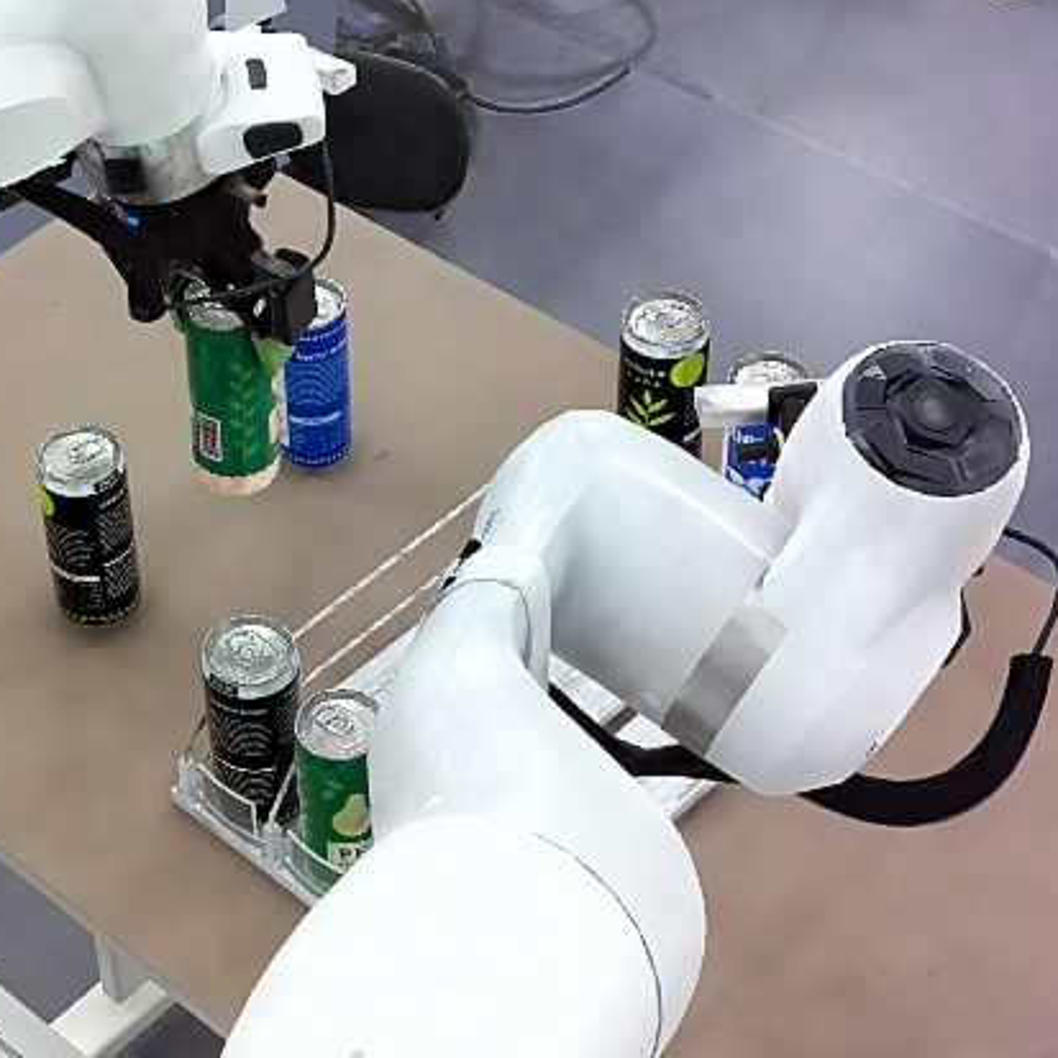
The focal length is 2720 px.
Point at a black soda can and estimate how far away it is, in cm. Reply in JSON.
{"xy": [242, 667], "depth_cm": 154.9}
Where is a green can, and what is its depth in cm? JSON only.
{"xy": [216, 362], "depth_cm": 154.7}
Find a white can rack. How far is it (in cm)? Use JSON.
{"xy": [267, 844], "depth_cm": 160.2}
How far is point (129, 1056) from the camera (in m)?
2.609
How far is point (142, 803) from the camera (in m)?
1.668
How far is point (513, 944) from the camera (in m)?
0.796
